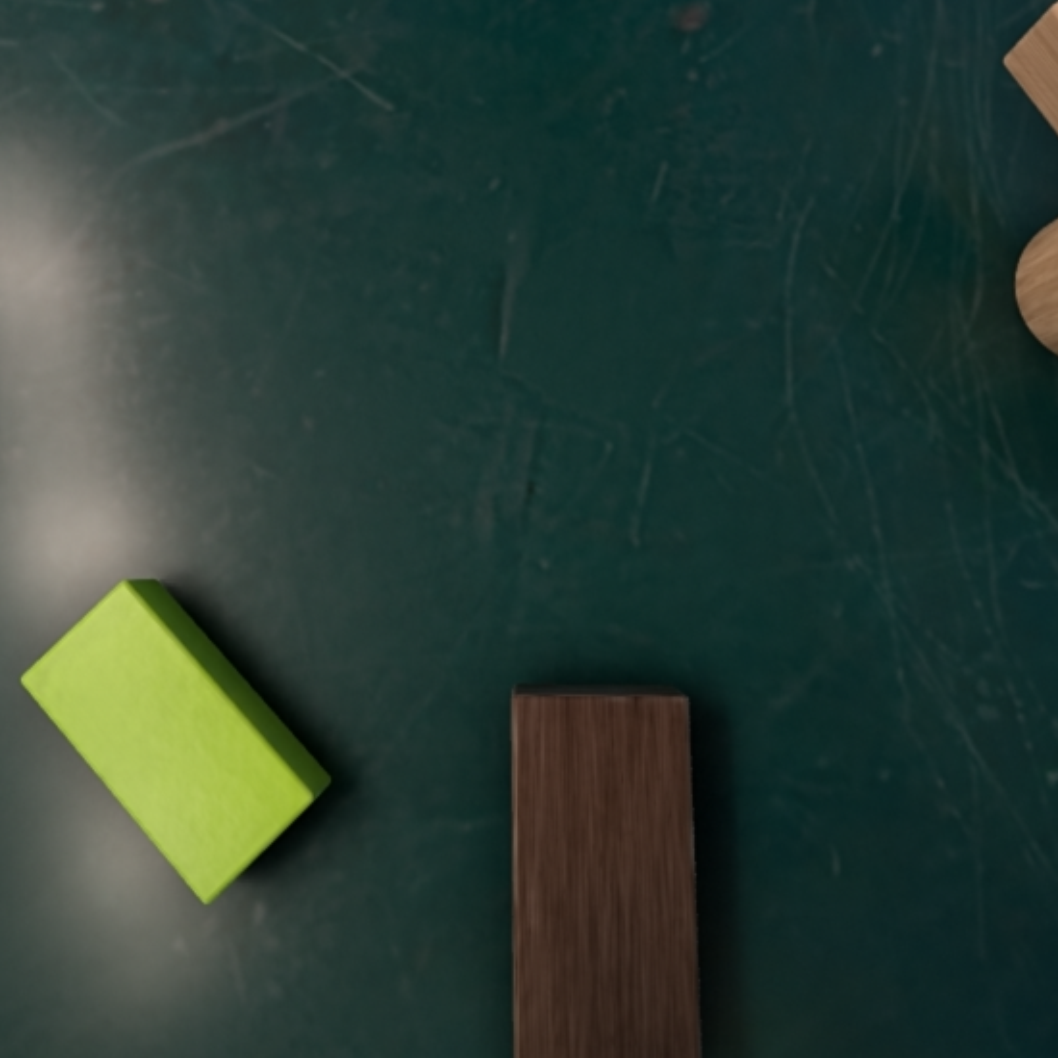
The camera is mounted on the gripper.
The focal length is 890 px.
the green block at pixel (166, 743) estimated length (inches):
1.9
